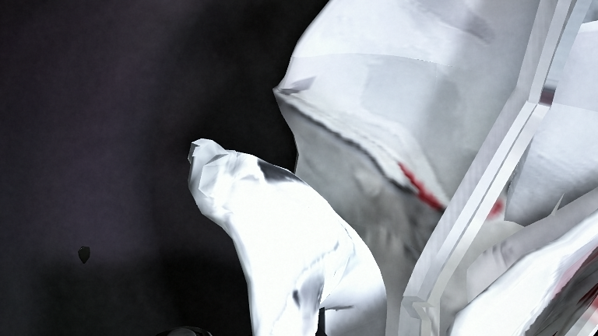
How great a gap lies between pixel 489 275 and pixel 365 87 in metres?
0.058

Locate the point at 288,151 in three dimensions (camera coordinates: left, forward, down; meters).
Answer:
(0.003, 0.173, -0.005)

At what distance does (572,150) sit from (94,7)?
11.1cm

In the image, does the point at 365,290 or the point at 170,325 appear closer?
the point at 365,290

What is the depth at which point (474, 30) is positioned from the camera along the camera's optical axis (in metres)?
0.132

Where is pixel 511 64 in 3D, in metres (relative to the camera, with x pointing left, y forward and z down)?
(-0.046, 0.137, -0.022)

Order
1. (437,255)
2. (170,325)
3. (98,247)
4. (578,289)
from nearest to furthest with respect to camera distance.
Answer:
(578,289) < (437,255) < (98,247) < (170,325)

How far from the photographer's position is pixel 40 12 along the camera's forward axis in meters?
0.133

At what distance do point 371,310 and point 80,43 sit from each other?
9.1cm

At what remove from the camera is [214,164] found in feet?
0.372

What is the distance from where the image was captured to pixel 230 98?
0.166m

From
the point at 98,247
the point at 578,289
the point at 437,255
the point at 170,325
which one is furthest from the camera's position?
the point at 170,325

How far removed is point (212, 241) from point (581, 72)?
0.111 meters

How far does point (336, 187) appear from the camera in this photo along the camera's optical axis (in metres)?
0.170

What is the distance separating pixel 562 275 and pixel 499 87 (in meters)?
0.051

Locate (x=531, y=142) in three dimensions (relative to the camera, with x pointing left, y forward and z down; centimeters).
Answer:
(-5.1, 13.9, -0.6)

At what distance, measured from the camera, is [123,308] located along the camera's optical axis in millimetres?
197

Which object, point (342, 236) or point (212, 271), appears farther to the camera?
point (212, 271)

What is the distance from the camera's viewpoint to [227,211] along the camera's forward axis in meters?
0.110

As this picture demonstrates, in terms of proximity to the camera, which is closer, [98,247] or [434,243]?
[434,243]

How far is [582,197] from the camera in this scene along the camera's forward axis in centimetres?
14.7

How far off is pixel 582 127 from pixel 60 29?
0.381 ft

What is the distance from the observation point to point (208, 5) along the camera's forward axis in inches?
6.08
